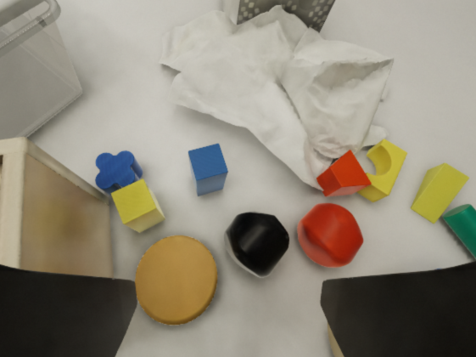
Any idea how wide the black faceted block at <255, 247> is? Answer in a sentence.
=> The span of the black faceted block at <255, 247> from edge to edge is 5.4 centimetres.
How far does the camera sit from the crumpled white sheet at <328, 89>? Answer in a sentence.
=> From where the picture was taken, the crumpled white sheet at <328, 89> is about 27.9 centimetres away.
